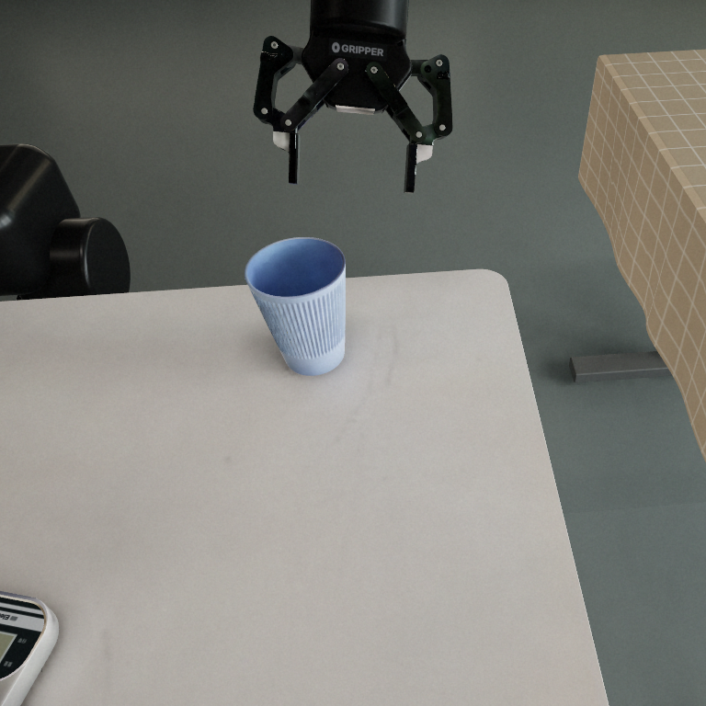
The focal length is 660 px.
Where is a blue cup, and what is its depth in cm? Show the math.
Position in the image: (297, 313)
Opposite edges: (295, 237), (295, 372)
Apparent size = 372 - 237 = 135 px
Physical size ≈ 12.0 cm
Depth = focal length * physical size / apparent size = 660 * 12.0 / 135 = 58.7 cm
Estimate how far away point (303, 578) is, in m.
0.47
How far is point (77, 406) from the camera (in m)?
0.58
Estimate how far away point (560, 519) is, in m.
0.49
